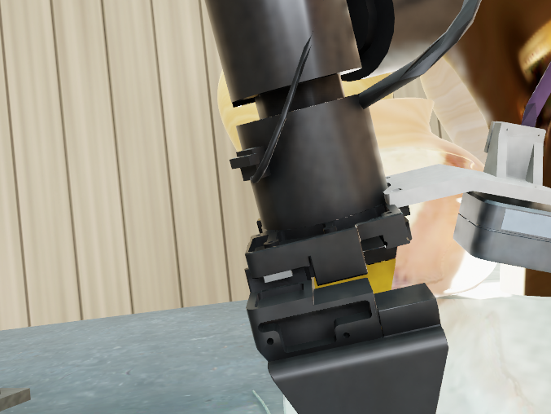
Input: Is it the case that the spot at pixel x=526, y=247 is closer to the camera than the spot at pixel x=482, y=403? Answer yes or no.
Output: Yes.
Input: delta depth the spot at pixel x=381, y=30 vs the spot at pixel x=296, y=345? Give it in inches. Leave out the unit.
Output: 2.3
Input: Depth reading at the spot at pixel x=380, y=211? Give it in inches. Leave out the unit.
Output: 10.0
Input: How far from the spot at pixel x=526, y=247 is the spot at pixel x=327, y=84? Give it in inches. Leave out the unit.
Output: 4.0
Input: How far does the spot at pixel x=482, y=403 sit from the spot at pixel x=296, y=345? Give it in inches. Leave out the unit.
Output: 15.6
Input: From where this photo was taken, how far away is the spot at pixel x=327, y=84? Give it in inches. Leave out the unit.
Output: 10.2
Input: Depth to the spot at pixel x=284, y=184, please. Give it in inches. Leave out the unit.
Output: 9.9
